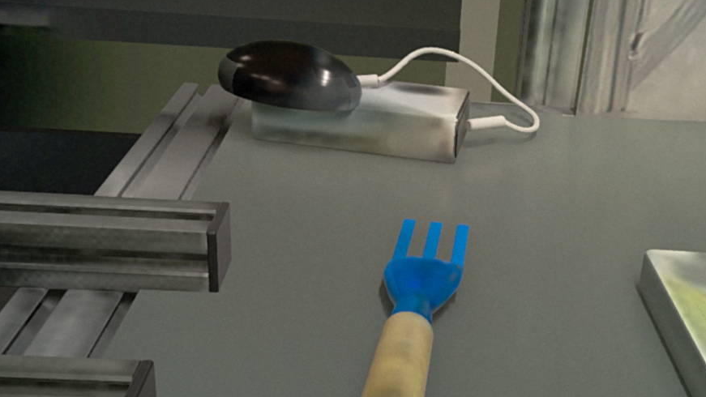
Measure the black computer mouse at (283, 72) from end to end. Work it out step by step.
Actual span ~ 8.5 cm
Endpoints: (219, 62), (361, 86)
Apparent span = sqrt((361 - 219)**2 + (86 - 62)**2) = 144 px
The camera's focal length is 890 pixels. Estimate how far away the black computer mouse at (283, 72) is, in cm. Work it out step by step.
Depth = focal length * actual span / apparent span = 890 * 8.5 / 144 = 52.5 cm
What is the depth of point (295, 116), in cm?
50.9
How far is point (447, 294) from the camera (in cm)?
35.4
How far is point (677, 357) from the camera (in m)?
0.337
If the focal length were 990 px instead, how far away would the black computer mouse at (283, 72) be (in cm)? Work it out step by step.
Depth = focal length * actual span / apparent span = 990 * 8.5 / 144 = 58.4 cm
